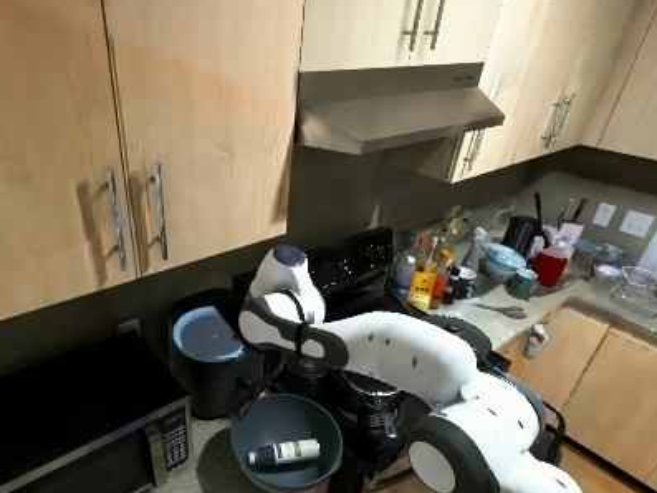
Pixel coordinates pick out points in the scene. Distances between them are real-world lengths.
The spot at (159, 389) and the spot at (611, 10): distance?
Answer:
2.17 m
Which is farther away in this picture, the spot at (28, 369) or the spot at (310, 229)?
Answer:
the spot at (310, 229)
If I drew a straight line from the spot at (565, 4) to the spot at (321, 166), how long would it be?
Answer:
0.96 m
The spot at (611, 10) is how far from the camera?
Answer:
2.00 m
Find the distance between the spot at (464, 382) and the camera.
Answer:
0.62 m
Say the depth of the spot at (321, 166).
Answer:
1.59 m
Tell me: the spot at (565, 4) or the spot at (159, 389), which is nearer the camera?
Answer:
the spot at (159, 389)
